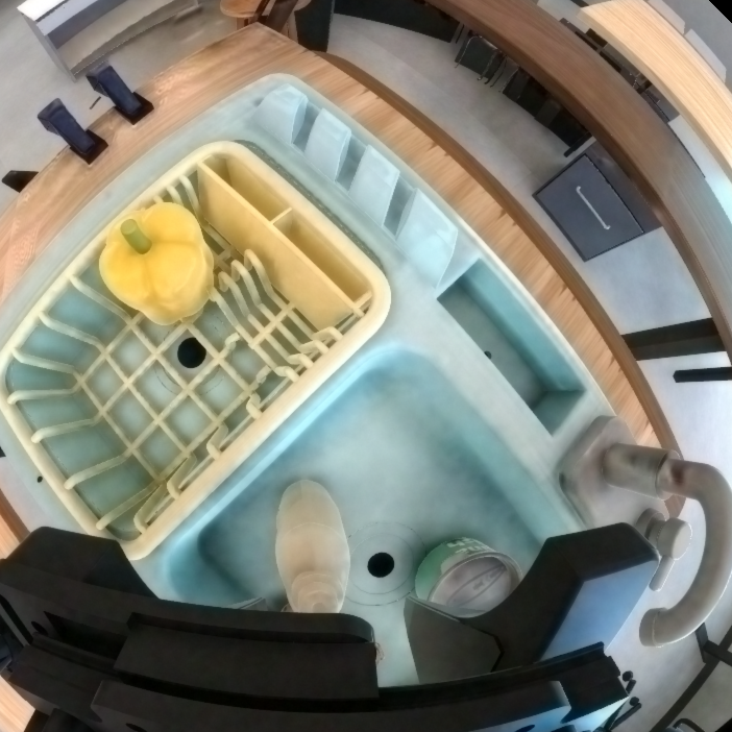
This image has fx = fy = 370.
Input: How far into the scene is the yellow dish rack @ <326, 292>, counting from the camera in centimetres? Leave out the unit.
Output: 16
Input: how far apart the yellow dish rack @ <326, 292> and the white bottle @ <310, 566>
Measure in centimetres. Leave out the unit.
Output: 11
Input: Between the blue clamp @ <98, 79> and the spot at pixel <435, 600>, how far is it in centimetres? Leave out the unit.
Output: 46
